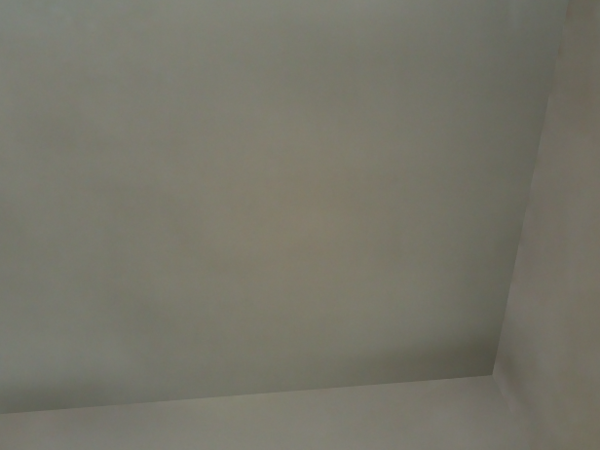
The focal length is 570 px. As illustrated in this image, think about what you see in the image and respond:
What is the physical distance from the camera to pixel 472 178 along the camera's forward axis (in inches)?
5.46

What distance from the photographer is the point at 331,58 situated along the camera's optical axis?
121 mm

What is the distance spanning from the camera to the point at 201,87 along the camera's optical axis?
12.2 cm

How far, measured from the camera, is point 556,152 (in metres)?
0.128

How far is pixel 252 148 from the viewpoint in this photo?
13.0cm

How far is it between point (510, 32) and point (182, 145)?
0.246ft

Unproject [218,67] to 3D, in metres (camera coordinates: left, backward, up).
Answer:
(0.017, -0.120, 0.033)

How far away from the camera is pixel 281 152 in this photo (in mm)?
131

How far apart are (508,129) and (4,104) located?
111 millimetres

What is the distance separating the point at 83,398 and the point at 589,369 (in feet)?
0.429

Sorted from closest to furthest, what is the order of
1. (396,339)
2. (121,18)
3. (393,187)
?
1. (121,18)
2. (393,187)
3. (396,339)

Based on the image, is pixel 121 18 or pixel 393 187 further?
pixel 393 187

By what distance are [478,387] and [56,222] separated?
0.409ft

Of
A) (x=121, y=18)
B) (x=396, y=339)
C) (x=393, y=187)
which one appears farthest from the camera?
(x=396, y=339)

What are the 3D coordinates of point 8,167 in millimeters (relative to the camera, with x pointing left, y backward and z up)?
(65, -127, 13)

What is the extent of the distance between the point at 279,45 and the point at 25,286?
3.39 inches

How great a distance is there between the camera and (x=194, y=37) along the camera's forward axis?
0.117m

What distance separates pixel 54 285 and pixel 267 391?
0.066 m

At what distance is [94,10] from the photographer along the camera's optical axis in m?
0.113

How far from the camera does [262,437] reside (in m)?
0.155

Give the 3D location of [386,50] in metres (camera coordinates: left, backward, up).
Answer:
(-0.018, -0.121, 0.037)

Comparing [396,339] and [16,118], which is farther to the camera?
[396,339]
